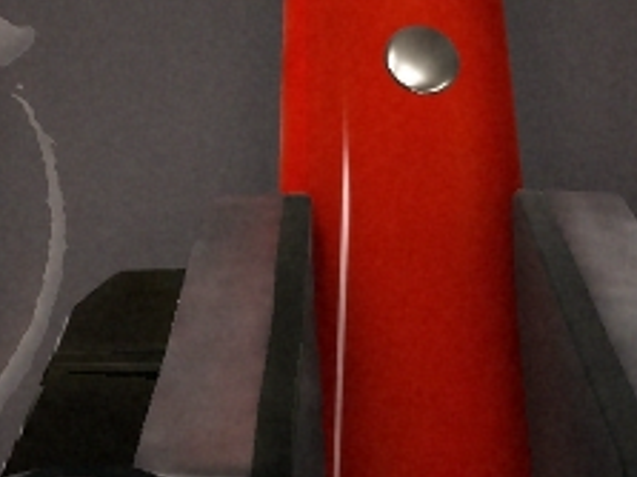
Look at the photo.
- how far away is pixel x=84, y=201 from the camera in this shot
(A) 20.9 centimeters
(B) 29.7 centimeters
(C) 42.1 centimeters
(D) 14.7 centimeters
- D
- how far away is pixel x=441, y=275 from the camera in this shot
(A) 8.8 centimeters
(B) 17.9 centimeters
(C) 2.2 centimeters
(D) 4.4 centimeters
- A
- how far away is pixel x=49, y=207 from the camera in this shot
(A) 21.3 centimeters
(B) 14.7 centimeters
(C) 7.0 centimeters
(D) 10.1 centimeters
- B
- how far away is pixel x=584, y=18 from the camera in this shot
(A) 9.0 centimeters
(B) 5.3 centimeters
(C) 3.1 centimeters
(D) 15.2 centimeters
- D
